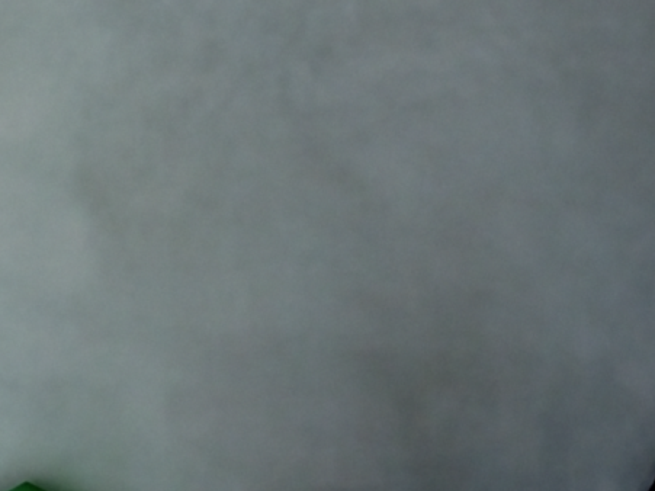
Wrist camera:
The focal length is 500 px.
The distance from the camera to the surface at (73,70) is 5.6 inches.
The distance from the camera to the surface at (398,125) is 5.6 inches.
The distance from the camera to the surface at (464,471) is 5.0 inches.
The distance from the camera to the surface at (392,179) is 5.5 inches.
The distance from the camera to the surface at (103,39) is 5.7 inches.
The distance from the camera to the surface at (134,215) is 5.4 inches.
